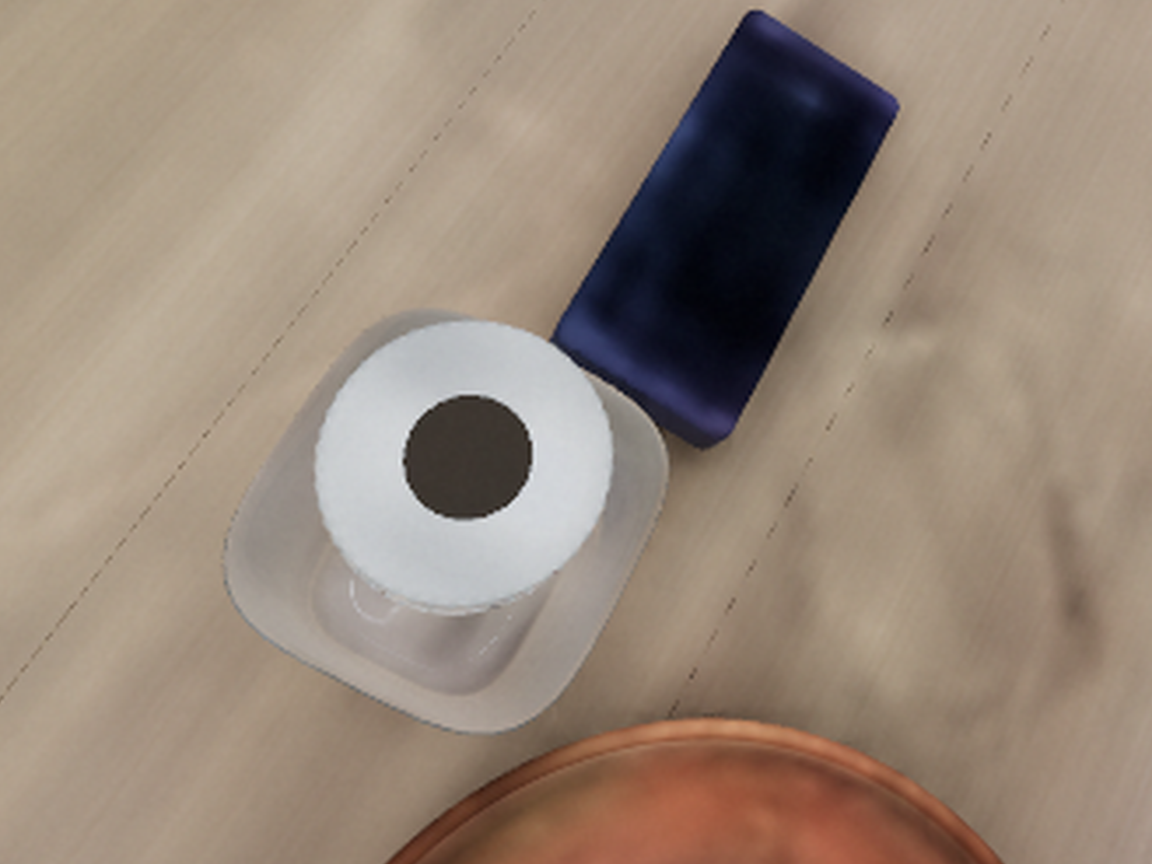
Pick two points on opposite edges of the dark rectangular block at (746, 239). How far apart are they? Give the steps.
Physical span: about 6.0 cm
Edges: (644, 178), (812, 278)
Apparent span = sqrt((812 - 644)^2 + (278 - 178)^2) = 196 px
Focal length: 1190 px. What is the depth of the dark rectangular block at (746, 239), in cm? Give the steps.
Depth = focal length * physical span / apparent span = 1190 * 6.0 / 196 = 36.4 cm
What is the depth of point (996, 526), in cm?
39.2
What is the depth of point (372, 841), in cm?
31.8
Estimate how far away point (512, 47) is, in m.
0.397
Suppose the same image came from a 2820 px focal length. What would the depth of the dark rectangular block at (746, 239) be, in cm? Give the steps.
Depth = focal length * physical span / apparent span = 2820 * 6.0 / 196 = 86.3 cm
